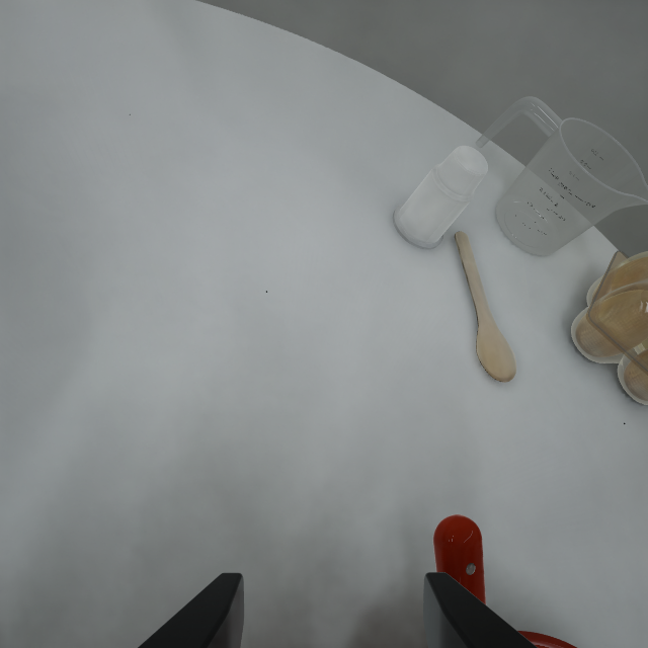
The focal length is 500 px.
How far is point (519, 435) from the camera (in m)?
0.326
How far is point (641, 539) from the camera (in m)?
0.321
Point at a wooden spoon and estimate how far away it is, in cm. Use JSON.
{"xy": [486, 350], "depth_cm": 35.0}
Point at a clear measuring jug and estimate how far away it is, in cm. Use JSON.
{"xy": [561, 175], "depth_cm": 37.0}
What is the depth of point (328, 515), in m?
0.251
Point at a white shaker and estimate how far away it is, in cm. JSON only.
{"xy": [411, 218], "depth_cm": 36.9}
